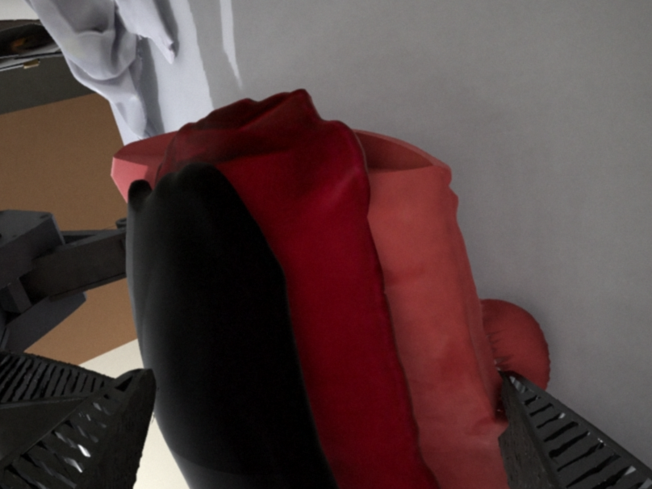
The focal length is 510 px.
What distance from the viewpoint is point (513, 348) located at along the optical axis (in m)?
0.120

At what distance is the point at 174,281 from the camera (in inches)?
4.96

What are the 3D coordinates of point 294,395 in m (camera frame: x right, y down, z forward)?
(-0.007, 0.032, 0.108)

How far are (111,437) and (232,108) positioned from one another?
0.075m

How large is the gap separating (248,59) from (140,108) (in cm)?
15.8

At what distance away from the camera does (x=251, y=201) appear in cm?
11.2

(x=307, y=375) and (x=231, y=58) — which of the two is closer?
(x=307, y=375)

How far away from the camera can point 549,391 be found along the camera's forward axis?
0.431ft

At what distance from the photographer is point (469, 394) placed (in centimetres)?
11.0

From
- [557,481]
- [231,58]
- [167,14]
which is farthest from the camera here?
[167,14]

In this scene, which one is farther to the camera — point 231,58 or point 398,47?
point 231,58

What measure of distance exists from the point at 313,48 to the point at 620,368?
12.5 centimetres

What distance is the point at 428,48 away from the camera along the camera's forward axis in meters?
0.123

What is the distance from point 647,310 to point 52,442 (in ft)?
0.399

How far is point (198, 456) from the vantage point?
12.8cm

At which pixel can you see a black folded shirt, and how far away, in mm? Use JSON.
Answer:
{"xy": [218, 314], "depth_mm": 113}

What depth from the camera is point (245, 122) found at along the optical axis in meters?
0.112

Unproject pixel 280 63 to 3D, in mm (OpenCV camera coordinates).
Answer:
(-17, -66, 186)
